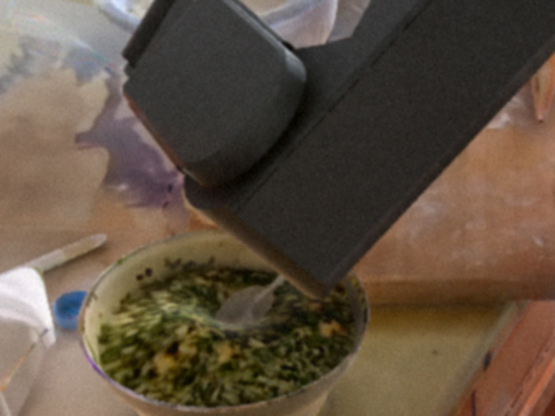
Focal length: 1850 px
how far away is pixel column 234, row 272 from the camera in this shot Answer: Seen from the camera, pixel column 234, row 272 lies at a depth of 4.5 feet.
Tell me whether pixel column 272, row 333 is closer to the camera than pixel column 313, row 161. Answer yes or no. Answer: No
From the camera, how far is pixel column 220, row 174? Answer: Along the camera's viewing axis, pixel column 220, row 174 is 3.0 feet out.
